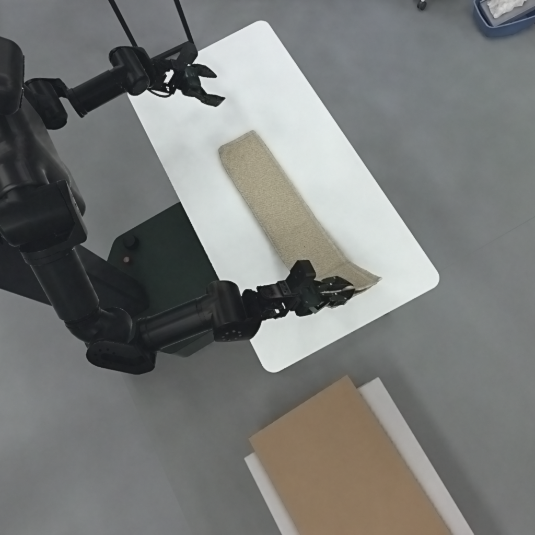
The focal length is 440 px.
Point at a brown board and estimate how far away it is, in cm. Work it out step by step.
Location: (369, 488)
Opposite edges: (293, 522), (399, 454)
Apparent span = √((399 - 293)² + (522 - 454)²) = 126 px
Physical span ≈ 43.6 cm
Distance from the camera = focal length × physical span / apparent span = 440 × 43.6 / 126 = 152.3 cm
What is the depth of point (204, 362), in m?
2.126
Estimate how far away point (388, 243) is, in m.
1.375
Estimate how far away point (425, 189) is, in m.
2.250
